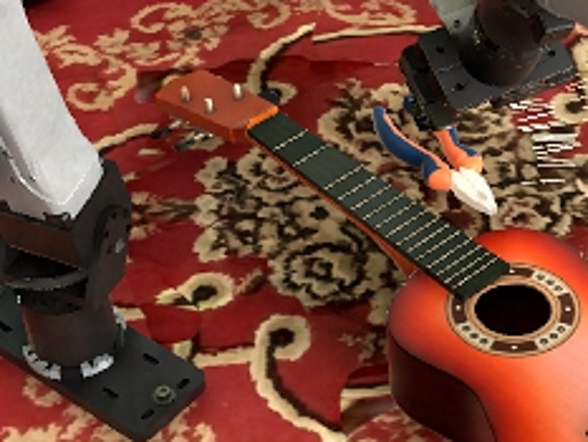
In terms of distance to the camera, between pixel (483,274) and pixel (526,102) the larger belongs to pixel (526,102).
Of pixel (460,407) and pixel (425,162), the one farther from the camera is pixel (425,162).
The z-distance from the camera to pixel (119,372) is 1062 millimeters.
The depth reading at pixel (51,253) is 1015 millimeters.
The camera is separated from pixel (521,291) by 1107 millimeters.
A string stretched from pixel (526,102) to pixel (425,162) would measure 133 millimeters.
